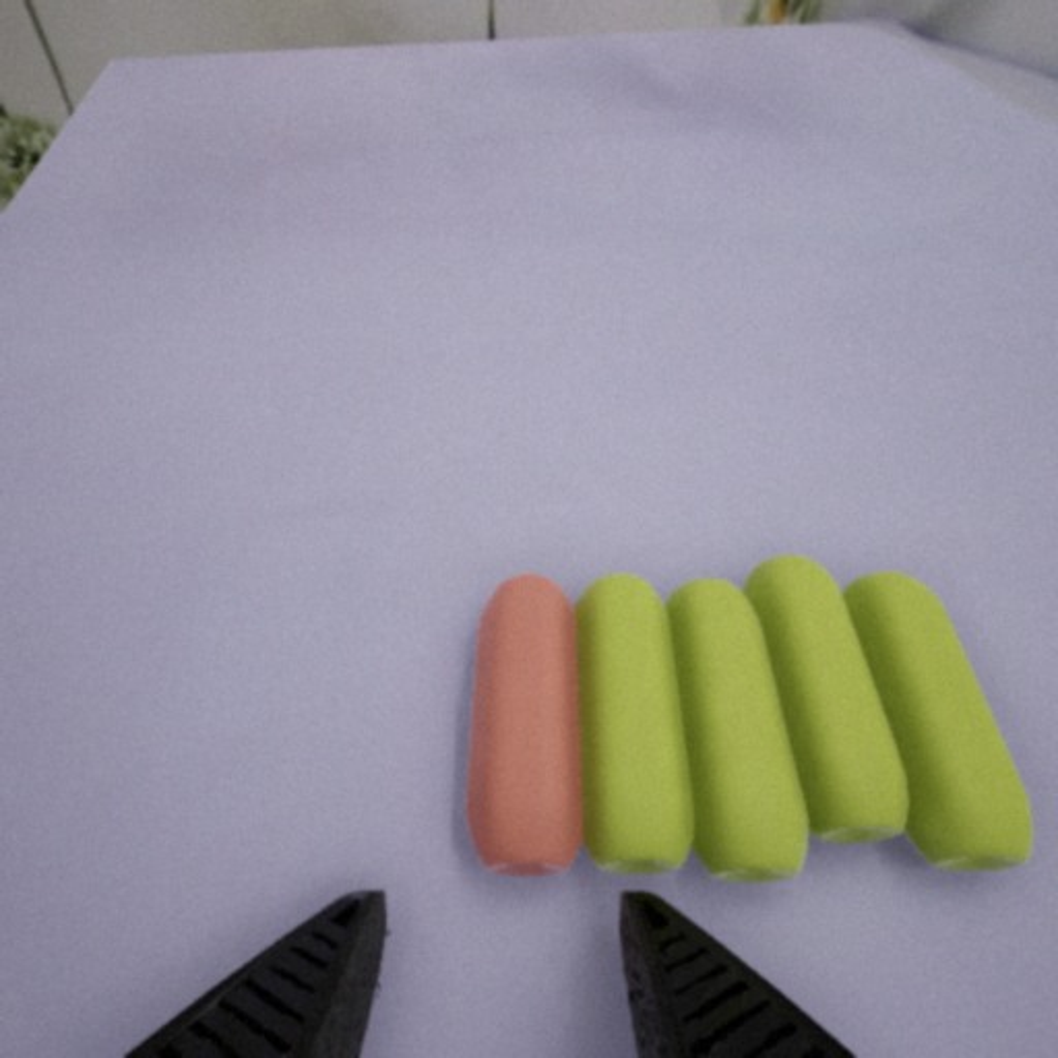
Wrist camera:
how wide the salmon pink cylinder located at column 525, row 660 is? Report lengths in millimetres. 19 millimetres
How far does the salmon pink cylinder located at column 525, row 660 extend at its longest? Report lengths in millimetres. 52 millimetres
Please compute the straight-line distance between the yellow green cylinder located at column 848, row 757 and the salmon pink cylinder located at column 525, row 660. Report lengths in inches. 2.2 inches
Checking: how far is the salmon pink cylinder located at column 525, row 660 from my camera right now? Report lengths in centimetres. 10.6 centimetres
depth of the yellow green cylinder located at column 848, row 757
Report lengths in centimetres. 9.5 centimetres
